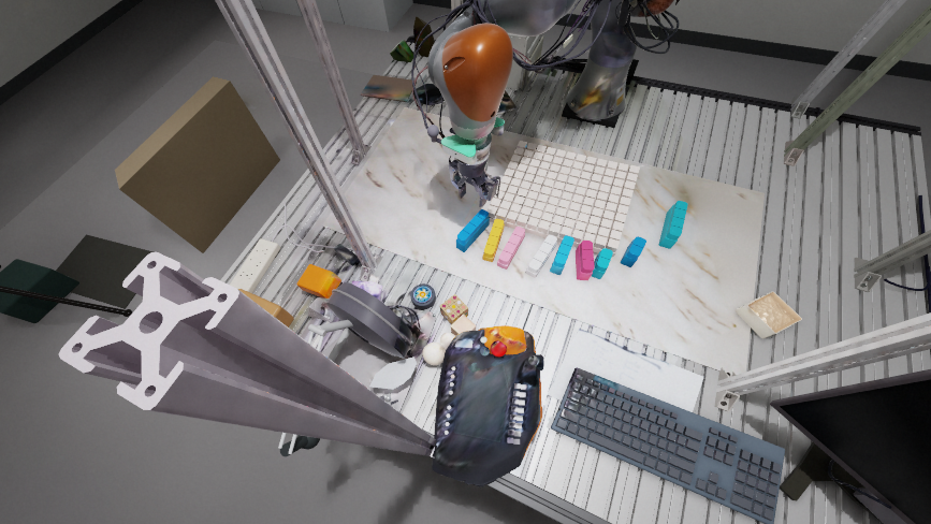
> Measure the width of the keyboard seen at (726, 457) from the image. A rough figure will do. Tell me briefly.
Probably around 16 cm.
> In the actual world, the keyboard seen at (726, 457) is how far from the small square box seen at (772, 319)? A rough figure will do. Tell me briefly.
Just about 36 cm.
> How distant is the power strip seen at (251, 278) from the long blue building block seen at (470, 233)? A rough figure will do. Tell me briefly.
Straight line: 66 cm.
